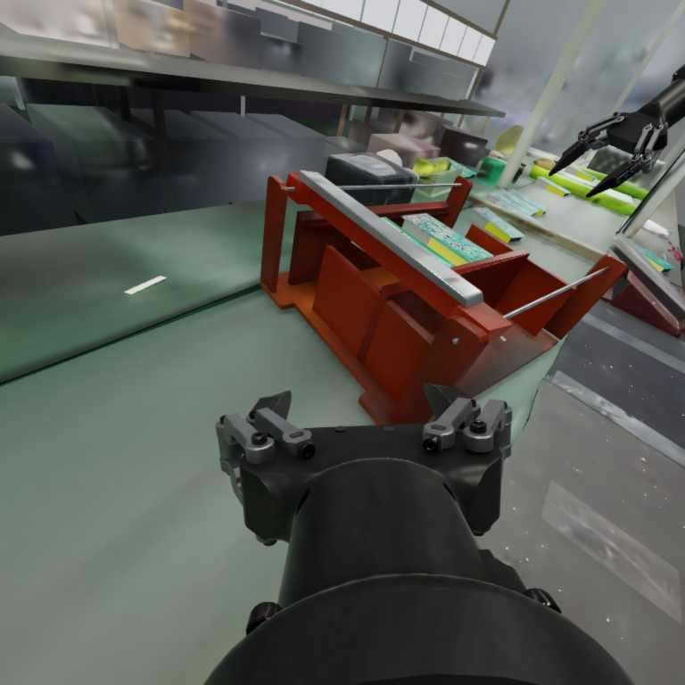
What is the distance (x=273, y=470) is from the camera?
0.368 feet

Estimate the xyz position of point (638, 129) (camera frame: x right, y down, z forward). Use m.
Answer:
(0.428, -0.308, 0.491)

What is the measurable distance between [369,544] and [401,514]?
0.011m

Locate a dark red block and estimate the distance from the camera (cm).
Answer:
(637, 306), 76.0 cm

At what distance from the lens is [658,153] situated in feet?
1.583

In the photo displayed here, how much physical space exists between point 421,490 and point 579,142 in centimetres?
69.6

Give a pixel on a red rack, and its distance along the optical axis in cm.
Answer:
(360, 298), 41.6 cm

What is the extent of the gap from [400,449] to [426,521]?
0.053 m

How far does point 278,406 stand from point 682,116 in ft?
2.261

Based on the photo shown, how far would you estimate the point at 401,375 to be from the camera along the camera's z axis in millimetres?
396

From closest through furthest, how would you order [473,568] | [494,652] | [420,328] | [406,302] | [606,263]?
[494,652]
[473,568]
[420,328]
[406,302]
[606,263]

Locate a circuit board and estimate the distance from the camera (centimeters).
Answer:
(492, 225), 98.8 centimeters

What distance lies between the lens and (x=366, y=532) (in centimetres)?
6.6

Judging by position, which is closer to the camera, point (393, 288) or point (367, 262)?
point (393, 288)

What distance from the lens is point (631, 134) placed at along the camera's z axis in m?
0.495

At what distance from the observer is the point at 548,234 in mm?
1030

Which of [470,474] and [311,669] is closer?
[311,669]

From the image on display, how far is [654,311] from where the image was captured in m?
0.746

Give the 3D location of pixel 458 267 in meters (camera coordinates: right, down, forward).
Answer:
(0.158, -0.102, 0.460)

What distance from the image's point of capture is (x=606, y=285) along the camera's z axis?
53.3 centimetres
